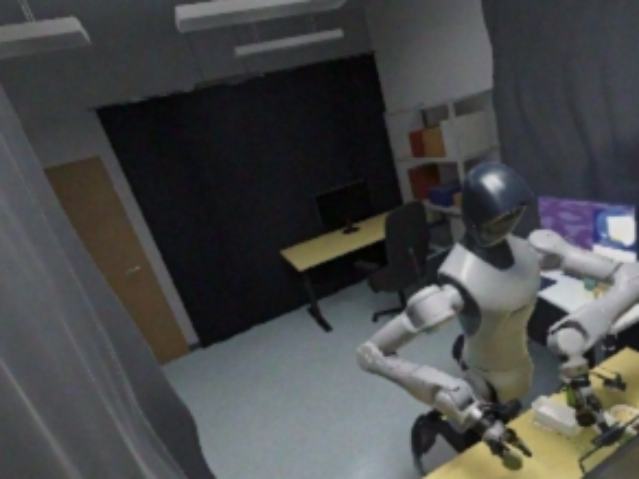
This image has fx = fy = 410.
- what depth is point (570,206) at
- around 6.2 ft
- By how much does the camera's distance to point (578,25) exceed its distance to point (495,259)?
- around 1.8 ft
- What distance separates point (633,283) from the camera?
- around 3.6 ft
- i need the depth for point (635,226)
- around 5.2 ft
